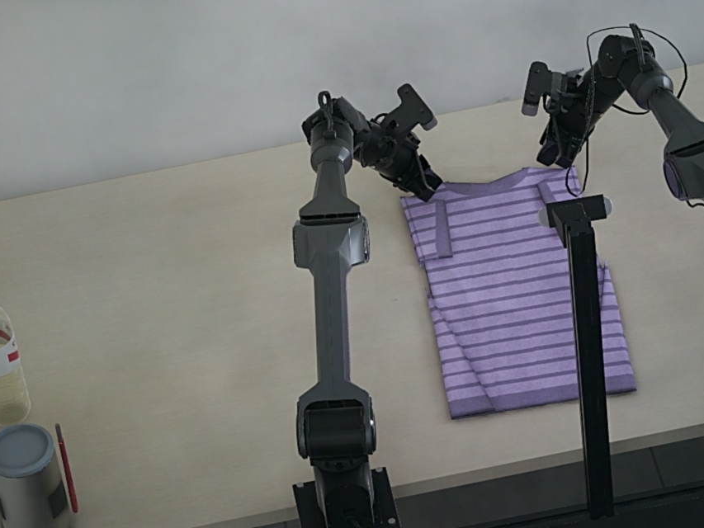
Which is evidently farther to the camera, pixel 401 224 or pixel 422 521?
pixel 422 521

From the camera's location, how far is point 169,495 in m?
4.305

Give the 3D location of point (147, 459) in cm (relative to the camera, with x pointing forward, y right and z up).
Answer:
(435.6, -27.0, -25.8)

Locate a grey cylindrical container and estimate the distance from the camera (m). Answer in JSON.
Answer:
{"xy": [25, 456], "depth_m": 4.183}

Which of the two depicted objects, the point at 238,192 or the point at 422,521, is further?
the point at 422,521

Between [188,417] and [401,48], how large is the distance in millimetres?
656

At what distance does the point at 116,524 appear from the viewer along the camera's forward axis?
14.037 ft

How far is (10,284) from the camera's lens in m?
4.623

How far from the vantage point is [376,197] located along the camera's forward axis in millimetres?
4673

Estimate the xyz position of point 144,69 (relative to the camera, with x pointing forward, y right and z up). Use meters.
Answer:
(4.635, -0.292, 0.273)

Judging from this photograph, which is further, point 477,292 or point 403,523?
point 403,523

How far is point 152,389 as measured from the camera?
175.05 inches

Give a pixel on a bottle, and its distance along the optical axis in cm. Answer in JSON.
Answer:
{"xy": [7, 388], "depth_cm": 436.7}

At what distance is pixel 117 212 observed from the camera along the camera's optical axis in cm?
470.7

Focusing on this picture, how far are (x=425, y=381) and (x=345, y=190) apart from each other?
28.6 cm

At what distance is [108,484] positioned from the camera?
433.0 cm

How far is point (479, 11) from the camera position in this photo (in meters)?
4.671

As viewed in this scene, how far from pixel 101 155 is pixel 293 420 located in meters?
0.578

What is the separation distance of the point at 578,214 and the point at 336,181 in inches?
20.43
